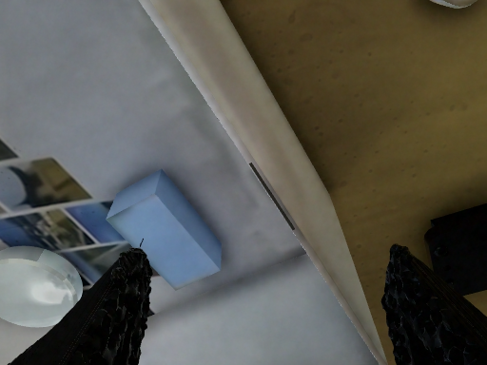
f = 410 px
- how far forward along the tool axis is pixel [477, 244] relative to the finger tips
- 0.130 m
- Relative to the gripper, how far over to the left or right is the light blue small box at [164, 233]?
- 0.051 m to the left
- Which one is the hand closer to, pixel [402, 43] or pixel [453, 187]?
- pixel [402, 43]
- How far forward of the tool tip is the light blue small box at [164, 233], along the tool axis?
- 0.084 m
